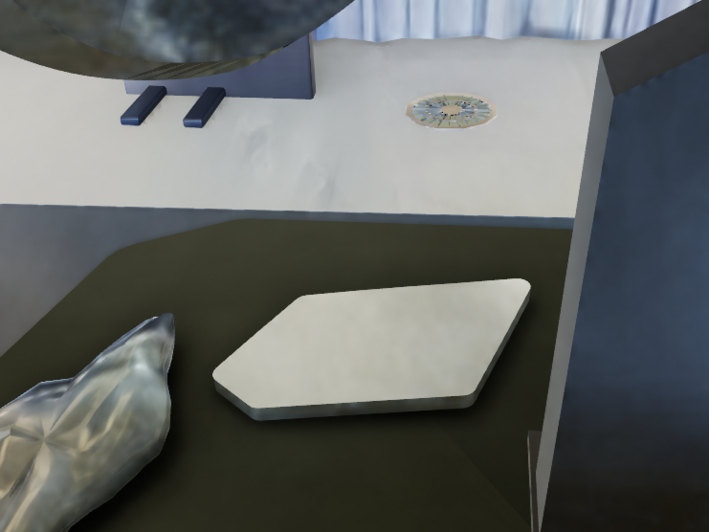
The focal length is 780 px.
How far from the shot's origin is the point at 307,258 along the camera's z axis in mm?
222

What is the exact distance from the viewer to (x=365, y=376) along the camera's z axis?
6.87 inches

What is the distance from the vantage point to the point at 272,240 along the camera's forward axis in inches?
9.05

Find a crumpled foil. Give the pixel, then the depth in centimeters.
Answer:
[4, 475], 14.4 centimeters

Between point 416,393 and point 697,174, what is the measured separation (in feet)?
0.286

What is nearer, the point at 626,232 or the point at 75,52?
the point at 75,52

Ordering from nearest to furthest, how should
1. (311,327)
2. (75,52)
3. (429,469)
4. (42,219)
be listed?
(75,52)
(429,469)
(311,327)
(42,219)

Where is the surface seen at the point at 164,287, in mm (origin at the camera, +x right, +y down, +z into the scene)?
(-52, 6, 212)

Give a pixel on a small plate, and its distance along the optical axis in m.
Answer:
[412, 356], 0.179 m

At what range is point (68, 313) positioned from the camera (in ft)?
0.670

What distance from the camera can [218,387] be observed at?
177mm

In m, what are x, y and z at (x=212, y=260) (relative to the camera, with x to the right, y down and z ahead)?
(-0.040, -0.001, 0.222)

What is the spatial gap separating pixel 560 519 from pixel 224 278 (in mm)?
113

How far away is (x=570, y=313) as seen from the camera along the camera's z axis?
11.9cm

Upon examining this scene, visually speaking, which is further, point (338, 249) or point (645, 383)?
point (338, 249)

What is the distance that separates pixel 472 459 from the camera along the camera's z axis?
0.527ft

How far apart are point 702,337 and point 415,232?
0.125 meters

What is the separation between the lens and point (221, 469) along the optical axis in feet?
0.526
